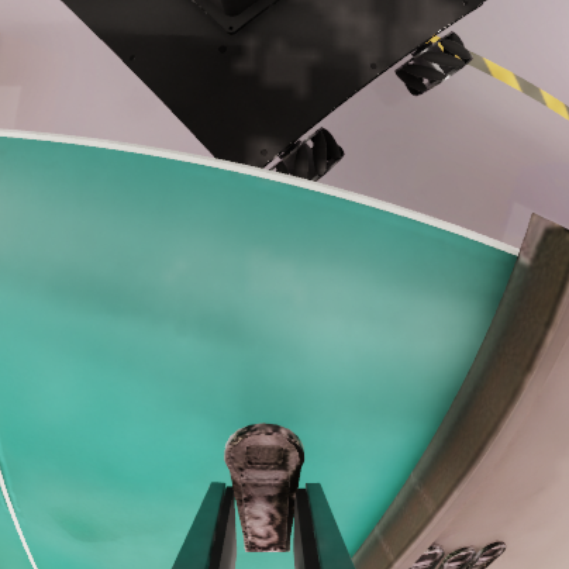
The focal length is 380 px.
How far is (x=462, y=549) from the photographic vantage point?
0.158 metres

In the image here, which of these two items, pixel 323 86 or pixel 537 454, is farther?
pixel 323 86

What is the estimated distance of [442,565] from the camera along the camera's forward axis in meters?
0.163

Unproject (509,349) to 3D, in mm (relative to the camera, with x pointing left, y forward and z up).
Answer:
(-75, 111, -21)

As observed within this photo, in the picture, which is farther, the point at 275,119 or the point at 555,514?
the point at 275,119

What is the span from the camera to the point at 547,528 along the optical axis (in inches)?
6.46

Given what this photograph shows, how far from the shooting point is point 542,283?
10.1cm

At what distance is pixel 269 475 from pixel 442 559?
0.159 metres

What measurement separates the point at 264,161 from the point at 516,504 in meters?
0.521

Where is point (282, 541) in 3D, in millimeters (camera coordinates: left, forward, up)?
(0, 102, -81)

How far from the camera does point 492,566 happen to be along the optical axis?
17.4 centimetres

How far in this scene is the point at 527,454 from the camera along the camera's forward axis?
0.450ft

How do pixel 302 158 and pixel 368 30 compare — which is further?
pixel 302 158

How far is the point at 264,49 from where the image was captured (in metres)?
0.495

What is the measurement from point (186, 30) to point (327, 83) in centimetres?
23.0

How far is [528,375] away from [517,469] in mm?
78

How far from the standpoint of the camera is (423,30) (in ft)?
1.589
